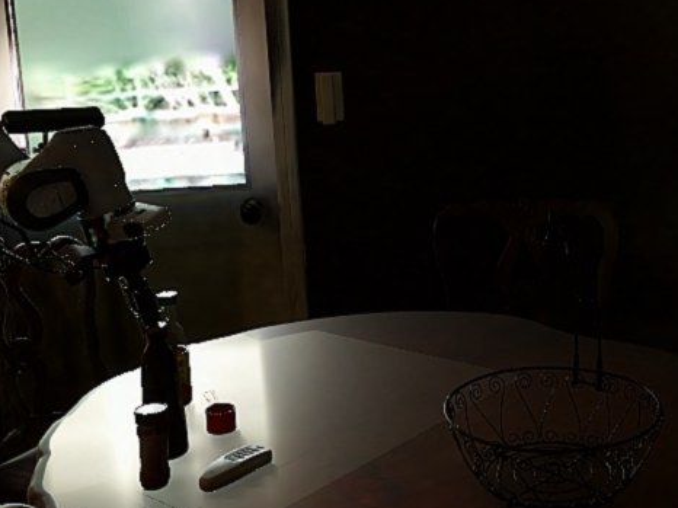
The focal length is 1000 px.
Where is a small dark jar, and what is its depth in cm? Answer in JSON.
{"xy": [157, 435], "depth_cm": 145.1}
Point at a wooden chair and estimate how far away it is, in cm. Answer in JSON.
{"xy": [518, 213], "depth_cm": 264.5}
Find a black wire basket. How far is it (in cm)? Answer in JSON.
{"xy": [656, 433], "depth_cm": 132.3}
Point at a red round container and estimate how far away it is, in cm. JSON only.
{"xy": [226, 417], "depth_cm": 164.6}
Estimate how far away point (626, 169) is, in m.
2.786
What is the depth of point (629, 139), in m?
2.774
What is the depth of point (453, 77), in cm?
273.9
